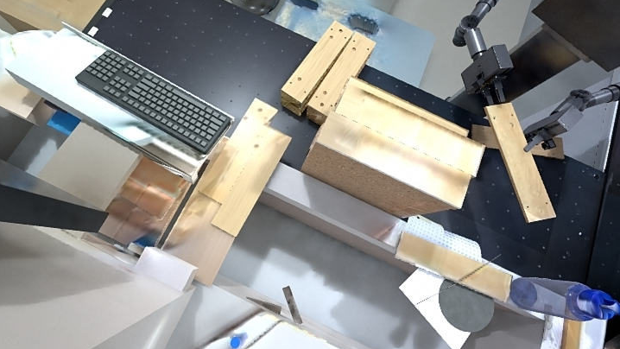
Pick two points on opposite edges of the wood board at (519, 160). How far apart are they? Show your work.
Actual size ≈ 38.0 cm
Endpoints: (498, 104), (541, 219)
Apparent size = √((541 − 498)² + (219 − 104)²) = 123 px
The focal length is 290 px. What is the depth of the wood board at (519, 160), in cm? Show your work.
Depth = focal length × actual size ÷ apparent size = 290 × 38.0 ÷ 123 = 89.6 cm
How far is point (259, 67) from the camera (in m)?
1.208
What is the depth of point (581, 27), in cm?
80.5
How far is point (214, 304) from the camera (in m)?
0.898
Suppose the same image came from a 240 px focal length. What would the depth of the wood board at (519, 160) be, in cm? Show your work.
Depth = focal length × actual size ÷ apparent size = 240 × 38.0 ÷ 123 = 74.1 cm
